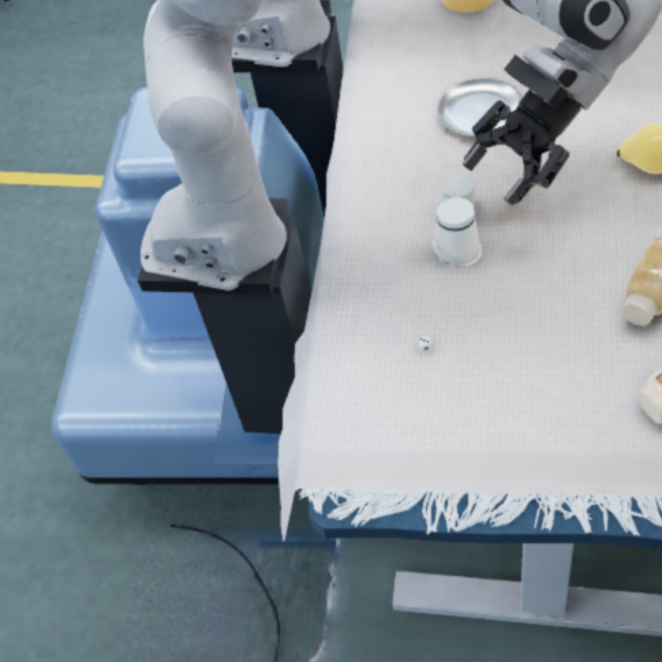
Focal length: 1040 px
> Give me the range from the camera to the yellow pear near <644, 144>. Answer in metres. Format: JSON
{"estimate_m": 1.54}
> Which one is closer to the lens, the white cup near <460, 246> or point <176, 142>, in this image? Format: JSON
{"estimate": "point <176, 142>"}
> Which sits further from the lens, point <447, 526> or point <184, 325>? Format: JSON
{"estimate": "point <184, 325>"}
